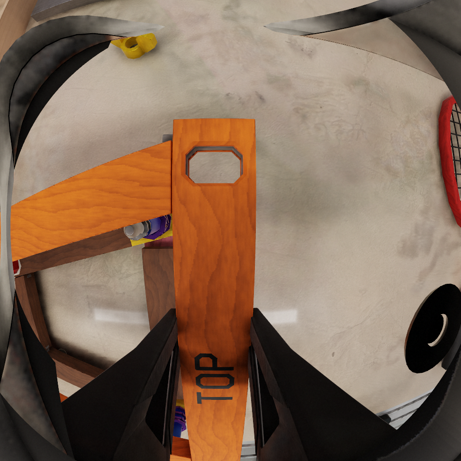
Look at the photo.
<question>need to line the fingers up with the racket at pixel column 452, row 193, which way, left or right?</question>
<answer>For the racket at pixel column 452, row 193, it's right.</answer>
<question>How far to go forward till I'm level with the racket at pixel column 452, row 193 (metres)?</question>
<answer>The racket at pixel column 452, row 193 is 0.103 metres ahead.</answer>
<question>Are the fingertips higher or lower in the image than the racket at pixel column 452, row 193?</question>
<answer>The fingertips are lower in the image.</answer>
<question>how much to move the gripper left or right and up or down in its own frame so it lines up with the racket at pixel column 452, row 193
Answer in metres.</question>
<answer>You'd move 0.259 metres to the right and 0.035 metres up.</answer>
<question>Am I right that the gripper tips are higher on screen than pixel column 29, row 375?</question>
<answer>Yes.</answer>
